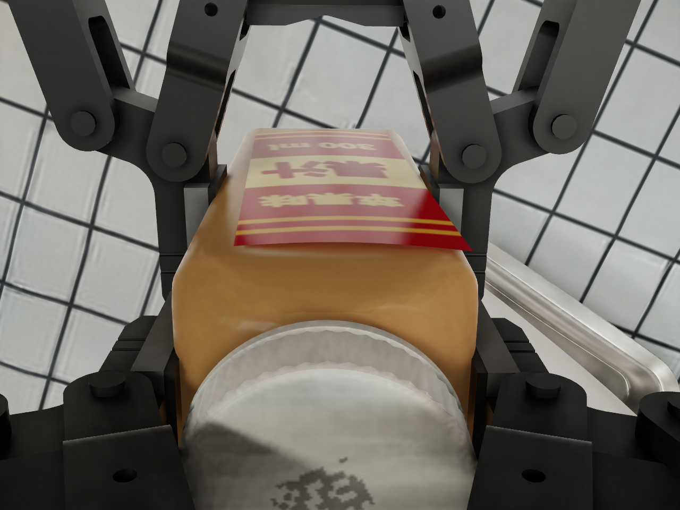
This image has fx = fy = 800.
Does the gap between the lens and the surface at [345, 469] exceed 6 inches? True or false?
False
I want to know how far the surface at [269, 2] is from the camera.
~6.2 inches
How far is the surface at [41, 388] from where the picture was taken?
~18.0 inches
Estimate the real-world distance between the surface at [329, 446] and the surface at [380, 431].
~0.3 inches
